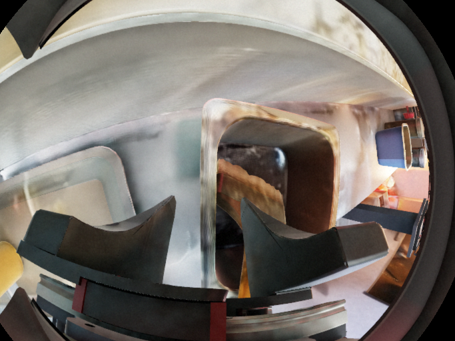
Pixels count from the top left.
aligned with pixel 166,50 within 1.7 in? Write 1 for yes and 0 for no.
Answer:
0
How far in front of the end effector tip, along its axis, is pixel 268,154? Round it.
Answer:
Approx. 3 in
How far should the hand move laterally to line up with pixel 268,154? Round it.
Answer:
3 in right
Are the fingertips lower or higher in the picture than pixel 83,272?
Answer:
Higher
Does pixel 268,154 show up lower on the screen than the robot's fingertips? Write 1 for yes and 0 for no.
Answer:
0
